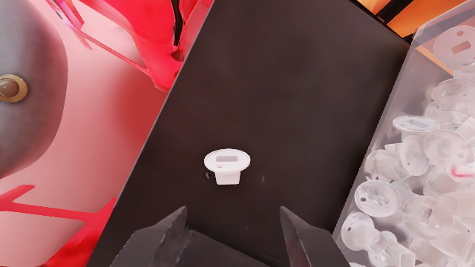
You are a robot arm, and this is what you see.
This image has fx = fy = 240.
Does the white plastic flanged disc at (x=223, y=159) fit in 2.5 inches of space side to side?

Yes.

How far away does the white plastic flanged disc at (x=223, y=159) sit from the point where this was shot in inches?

That's 7.3 inches.

